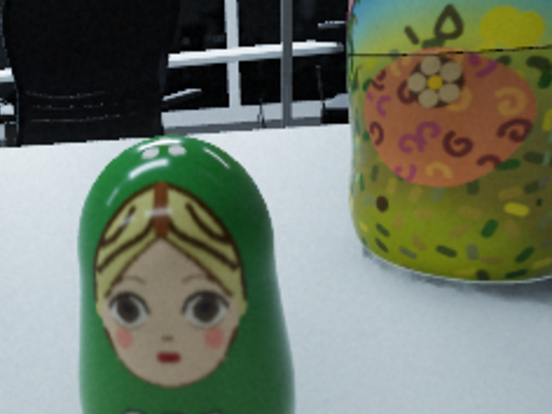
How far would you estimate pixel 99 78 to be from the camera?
131.1cm

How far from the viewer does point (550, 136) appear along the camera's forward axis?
6.28 inches

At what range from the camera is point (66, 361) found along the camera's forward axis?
0.13 metres

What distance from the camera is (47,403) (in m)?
0.11

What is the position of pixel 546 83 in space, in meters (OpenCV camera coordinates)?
(0.063, -0.031, 0.154)

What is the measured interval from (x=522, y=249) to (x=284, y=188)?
0.431ft

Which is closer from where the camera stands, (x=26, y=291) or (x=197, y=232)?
(x=197, y=232)

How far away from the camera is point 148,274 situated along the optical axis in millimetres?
56

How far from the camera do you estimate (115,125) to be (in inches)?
54.49

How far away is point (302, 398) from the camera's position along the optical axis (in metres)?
0.12

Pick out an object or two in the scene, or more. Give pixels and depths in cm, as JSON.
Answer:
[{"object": "green doll", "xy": [218, 408], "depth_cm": 6.1}, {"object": "office chair", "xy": [113, 57], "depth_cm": 127.6}, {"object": "large pink doll", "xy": [468, 190], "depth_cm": 16.6}]

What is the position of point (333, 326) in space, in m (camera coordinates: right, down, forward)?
(0.013, 0.033, 0.153)

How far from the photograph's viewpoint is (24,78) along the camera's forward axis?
1308mm

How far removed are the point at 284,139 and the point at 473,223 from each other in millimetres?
249

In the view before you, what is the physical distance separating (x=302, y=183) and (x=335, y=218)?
0.187 feet
